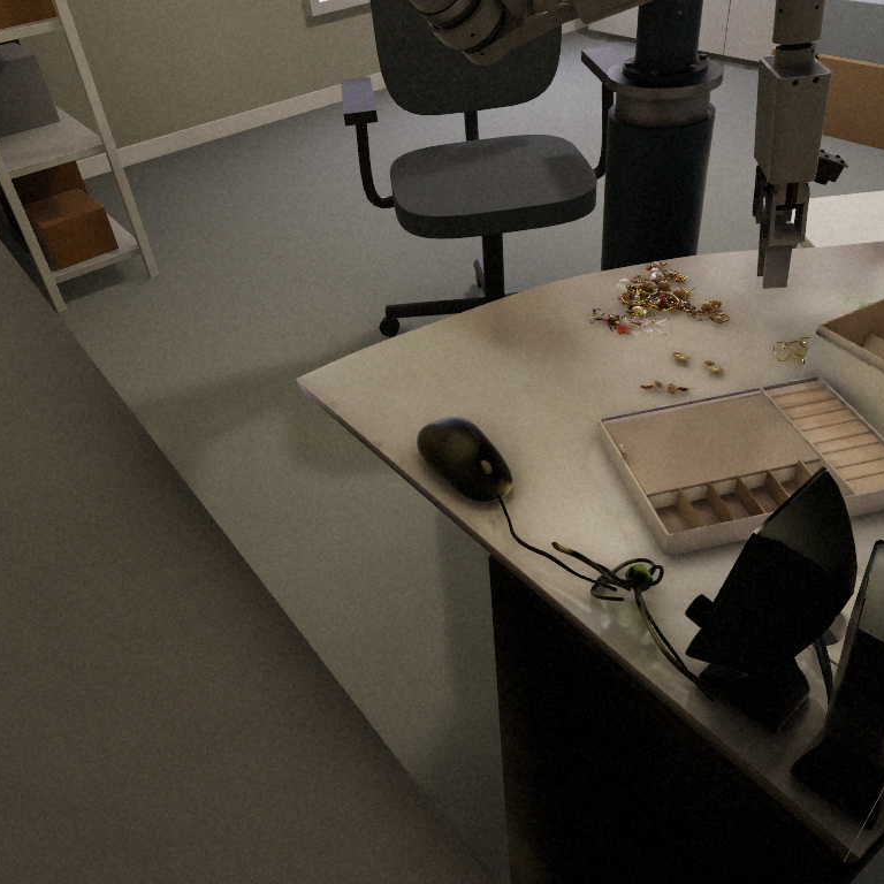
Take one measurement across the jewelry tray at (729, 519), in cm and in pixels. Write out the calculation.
Physical size ≈ 22.7 cm
Edges: (625, 488), (880, 434)
Apparent size = √((880 − 625)² + (488 − 434)²) = 261 px
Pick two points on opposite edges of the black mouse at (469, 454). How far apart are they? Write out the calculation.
Physical size ≈ 5.4 cm
Edges: (444, 481), (487, 437)
Apparent size = √((487 − 444)² + (481 − 437)²) = 62 px
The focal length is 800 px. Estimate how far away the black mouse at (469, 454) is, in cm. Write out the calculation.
Depth = focal length × physical size ÷ apparent size = 800 × 5.4 ÷ 62 = 69.7 cm
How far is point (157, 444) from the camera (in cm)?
201.9
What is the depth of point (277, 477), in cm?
187.8
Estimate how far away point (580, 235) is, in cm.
270.0
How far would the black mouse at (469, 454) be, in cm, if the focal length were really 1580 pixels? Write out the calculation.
Depth = focal length × physical size ÷ apparent size = 1580 × 5.4 ÷ 62 = 137.6 cm
